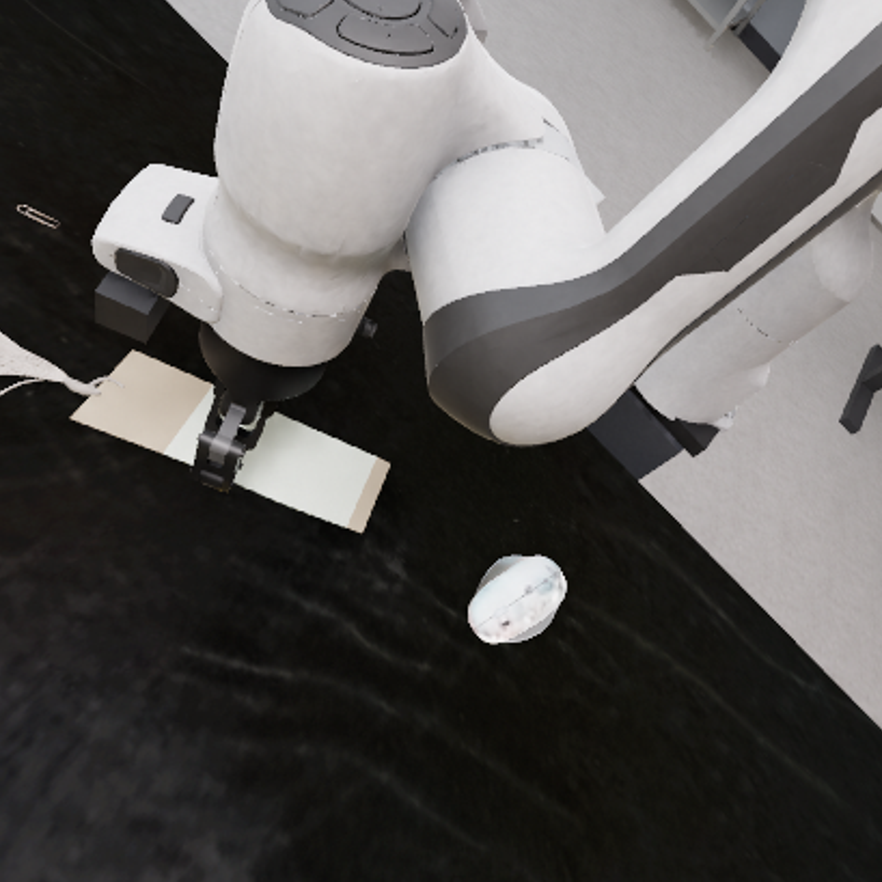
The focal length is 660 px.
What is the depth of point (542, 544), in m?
0.606
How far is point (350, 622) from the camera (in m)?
0.492
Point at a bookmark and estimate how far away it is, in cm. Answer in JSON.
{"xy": [145, 417], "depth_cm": 47.7}
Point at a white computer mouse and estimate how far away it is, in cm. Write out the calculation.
Pixel: (516, 587)
Opposite edges: (481, 582), (551, 617)
Size in the image = sqrt((551 - 481)**2 + (617 - 582)**2) = 78 px
Physical size ~ 6.9 cm
Distance = focal length * physical size / size in the image = 660 * 6.9 / 78 = 58.4 cm
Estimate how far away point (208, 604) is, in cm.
45.1
